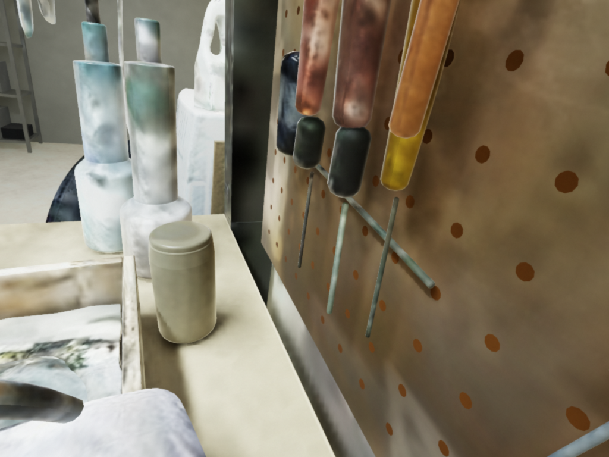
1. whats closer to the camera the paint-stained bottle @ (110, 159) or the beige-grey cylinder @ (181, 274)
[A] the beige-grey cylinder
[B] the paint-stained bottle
[A]
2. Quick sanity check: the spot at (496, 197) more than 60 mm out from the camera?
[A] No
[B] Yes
[B]
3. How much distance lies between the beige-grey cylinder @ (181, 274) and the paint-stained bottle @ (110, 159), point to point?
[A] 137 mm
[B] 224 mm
[A]
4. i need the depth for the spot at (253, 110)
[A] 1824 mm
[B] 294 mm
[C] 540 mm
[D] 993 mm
[B]
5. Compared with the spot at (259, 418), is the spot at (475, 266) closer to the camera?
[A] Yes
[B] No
[A]
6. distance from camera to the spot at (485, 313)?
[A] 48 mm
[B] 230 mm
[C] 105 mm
[C]
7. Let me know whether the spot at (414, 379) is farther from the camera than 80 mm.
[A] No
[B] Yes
[B]
